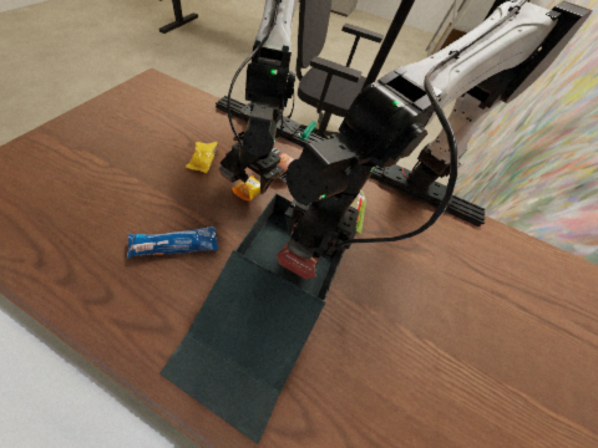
Which is more close to camera, the small yellow snack packet at (247,187) or the blue wrapped snack bar at (177,245)?
Answer:
the blue wrapped snack bar
Estimate the real-world distance between point (488,439) and point (50,194). Measure in m.
Answer:
approximately 1.044 m
Is point (157,115) set back farther from the camera than the dark green box at (229,371)? Yes or no?
Answer:
yes
I need to know which of point (488,439) and point (562,299) is farther from the camera.
Answer:
point (562,299)
How far does the small yellow snack packet at (247,187) sit from the dark green box at (229,371), in m?
Answer:
approximately 0.414 m
What's the range from the camera to point (176,266), in m?
Answer:
approximately 0.479 m
What's the distance to point (71,447) from the camera position, in m?
Answer:
approximately 0.213 m
